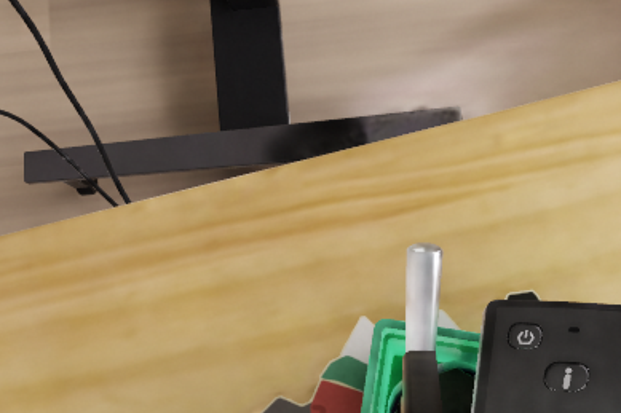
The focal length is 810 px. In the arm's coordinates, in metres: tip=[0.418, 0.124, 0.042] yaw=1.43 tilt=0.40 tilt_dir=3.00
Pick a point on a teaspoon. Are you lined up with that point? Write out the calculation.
Teaspoon: pixel (428, 260)
Spot straight below the gripper: (543, 394)
Offset right in the picture: about -0.026 m
Offset up in the picture: about 0.028 m
Picture right, in the arm's axes = (cos(yaw), sin(yaw)) = (cos(1.43), sin(1.43)) = (0.140, 0.990)
Picture up, in the arm's axes = (-sin(yaw), cos(yaw)) = (-0.990, 0.140)
Move = offset right * picture right + offset up * picture up = -0.026 * (0.140, 0.990) + 0.028 * (-0.990, 0.140) = (-0.031, -0.022) m
New position = tip + move = (0.418, 0.124) + (-0.031, -0.022) = (0.387, 0.102) m
Length of the move = sqrt((-0.031)^2 + (-0.022)^2) = 0.038 m
Lined up (within 0.02 m)? 0.038 >= 0.02, so no
